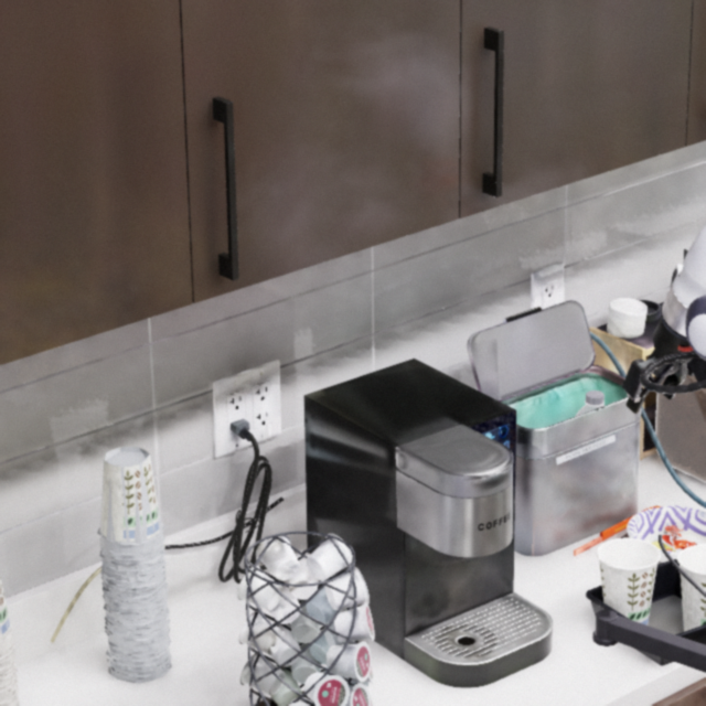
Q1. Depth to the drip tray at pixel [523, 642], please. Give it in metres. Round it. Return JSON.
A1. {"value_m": 3.2}

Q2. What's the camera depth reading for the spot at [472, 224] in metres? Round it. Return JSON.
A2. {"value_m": 3.6}

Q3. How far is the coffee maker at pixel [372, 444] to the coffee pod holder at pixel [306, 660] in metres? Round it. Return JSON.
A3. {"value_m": 0.4}

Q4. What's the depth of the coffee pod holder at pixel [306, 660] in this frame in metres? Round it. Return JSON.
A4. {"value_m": 3.0}

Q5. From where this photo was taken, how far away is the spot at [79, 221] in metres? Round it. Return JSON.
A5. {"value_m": 2.7}

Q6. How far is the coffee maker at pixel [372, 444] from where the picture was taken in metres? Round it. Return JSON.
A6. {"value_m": 3.2}

